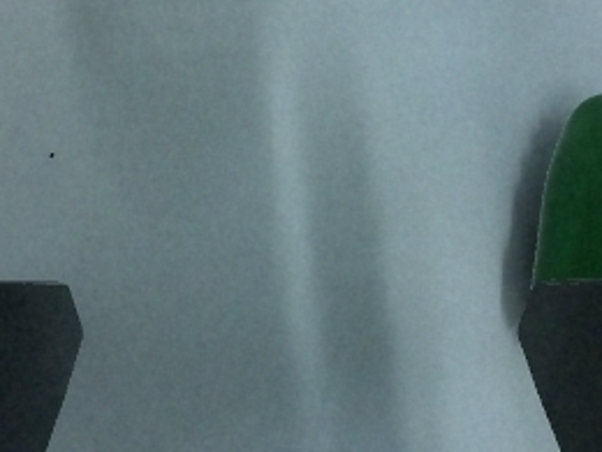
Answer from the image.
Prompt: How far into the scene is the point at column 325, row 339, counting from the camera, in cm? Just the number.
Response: 17

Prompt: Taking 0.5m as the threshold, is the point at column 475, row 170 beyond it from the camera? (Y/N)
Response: N

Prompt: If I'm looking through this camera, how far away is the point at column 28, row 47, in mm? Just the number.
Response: 151

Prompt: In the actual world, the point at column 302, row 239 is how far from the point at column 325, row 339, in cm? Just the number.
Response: 3

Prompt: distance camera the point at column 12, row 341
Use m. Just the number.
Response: 0.07

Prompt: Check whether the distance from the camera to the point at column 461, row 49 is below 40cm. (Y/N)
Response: Y

